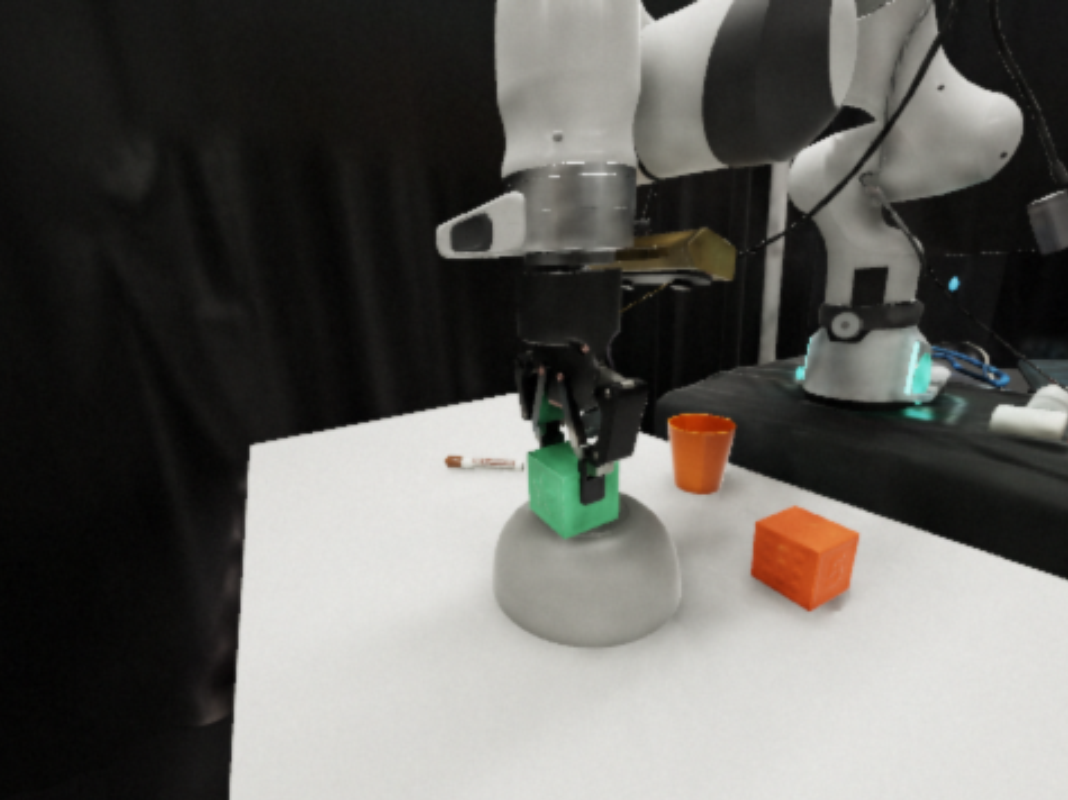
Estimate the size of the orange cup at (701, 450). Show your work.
Physical size ≈ 10.8 cm
Opposite edges: (701, 413), (701, 493)
Size in pixels = 493 - 413 = 80 px
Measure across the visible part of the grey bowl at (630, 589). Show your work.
Physical size ≈ 15.6 cm
Opposite edges: (492, 581), (678, 563)
Size in pixels = sqrt((678 - 492)^2 + (581 - 563)^2) = 187 px
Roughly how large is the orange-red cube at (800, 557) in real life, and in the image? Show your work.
Physical size ≈ 7.8 cm
Opposite edges: (784, 596), (819, 514)
Size in pixels = sqrt((819 - 784)^2 + (596 - 514)^2) = 89 px
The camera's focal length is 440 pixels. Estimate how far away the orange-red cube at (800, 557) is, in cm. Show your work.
Depth = focal length * physical size / size in pixels = 440 * 7.8 / 89 = 38.6 cm
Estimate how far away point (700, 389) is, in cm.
81.8
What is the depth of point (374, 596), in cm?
39.9
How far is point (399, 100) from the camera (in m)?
1.002
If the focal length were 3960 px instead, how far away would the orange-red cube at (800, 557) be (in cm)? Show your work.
Depth = focal length * physical size / size in pixels = 3960 * 7.8 / 89 = 347.1 cm
